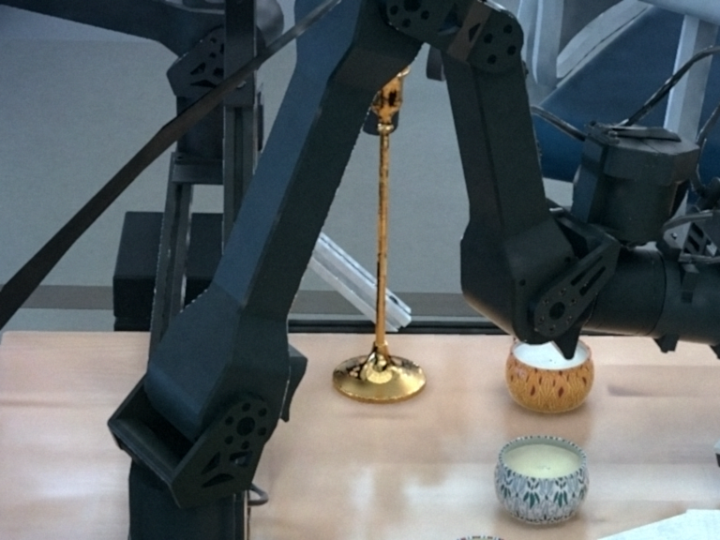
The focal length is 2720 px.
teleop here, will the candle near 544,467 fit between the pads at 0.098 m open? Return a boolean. true
